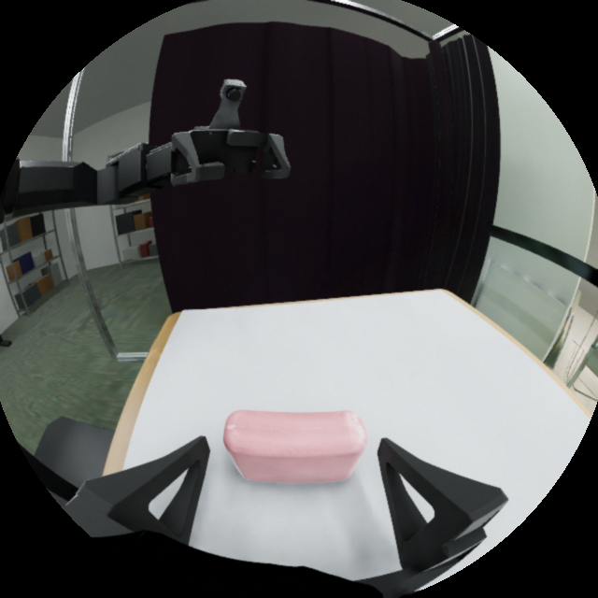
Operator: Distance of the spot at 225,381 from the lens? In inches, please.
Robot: 7.7 in.
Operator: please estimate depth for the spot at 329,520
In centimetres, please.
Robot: 8.4 cm.
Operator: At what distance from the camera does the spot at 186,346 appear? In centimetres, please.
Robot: 24.0 cm.
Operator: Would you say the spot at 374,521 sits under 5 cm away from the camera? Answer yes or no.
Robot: No.
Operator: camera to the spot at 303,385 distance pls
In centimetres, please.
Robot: 19.5 cm.
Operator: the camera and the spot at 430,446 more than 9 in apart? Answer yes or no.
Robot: No.
